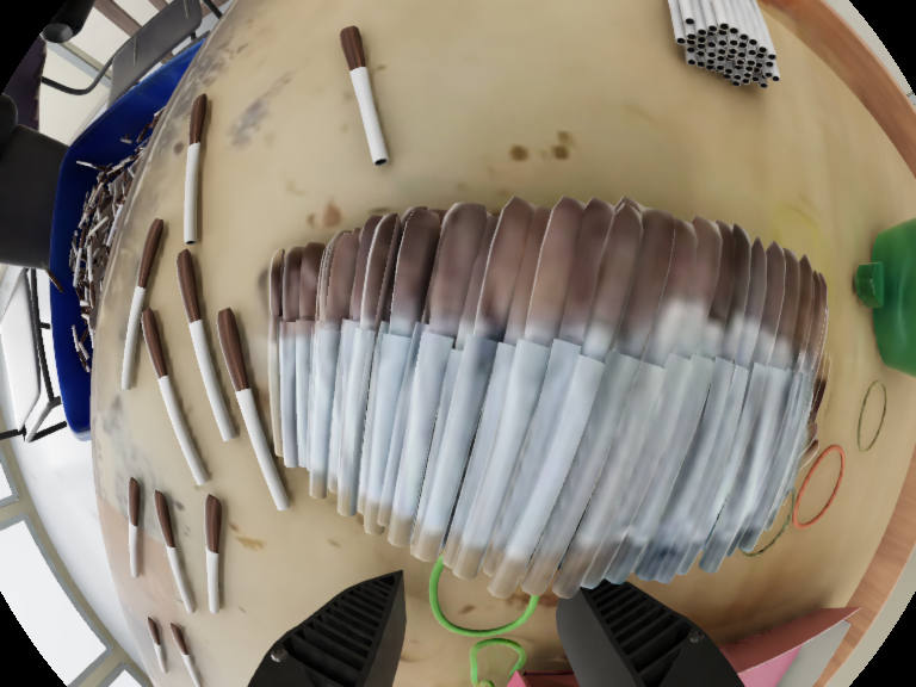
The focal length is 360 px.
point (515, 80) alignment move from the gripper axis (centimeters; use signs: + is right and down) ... [1.1, -16.7]
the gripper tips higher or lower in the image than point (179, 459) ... lower
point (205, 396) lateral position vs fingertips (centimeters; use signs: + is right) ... -9.3
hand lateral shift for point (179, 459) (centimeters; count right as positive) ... -11.2
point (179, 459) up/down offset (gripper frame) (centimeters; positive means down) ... -3.6
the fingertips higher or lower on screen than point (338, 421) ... lower
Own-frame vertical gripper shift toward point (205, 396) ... up
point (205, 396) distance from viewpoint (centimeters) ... 10.0
